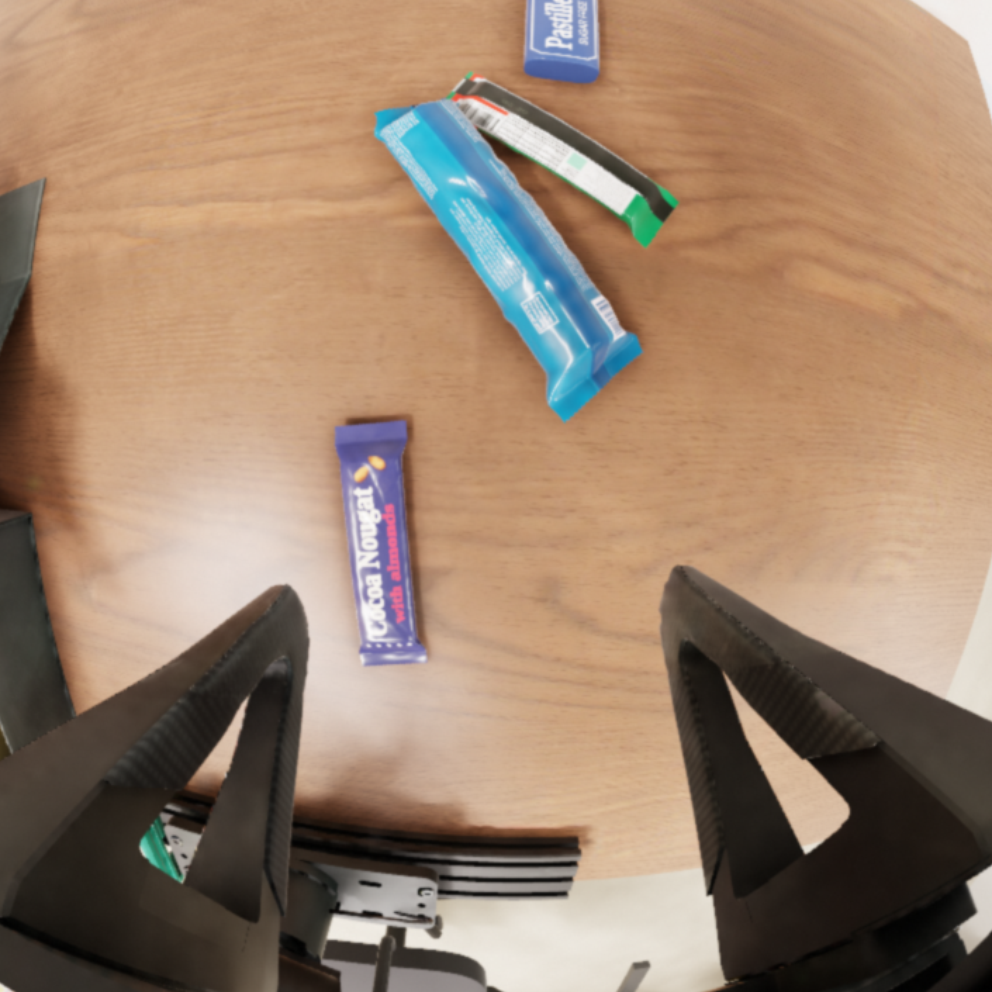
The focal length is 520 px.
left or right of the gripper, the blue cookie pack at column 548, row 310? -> right
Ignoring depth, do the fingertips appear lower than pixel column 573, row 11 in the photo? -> yes
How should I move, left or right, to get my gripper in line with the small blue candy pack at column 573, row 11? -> right
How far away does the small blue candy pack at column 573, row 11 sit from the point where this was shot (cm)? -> 18.8
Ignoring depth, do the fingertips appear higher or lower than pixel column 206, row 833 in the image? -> higher
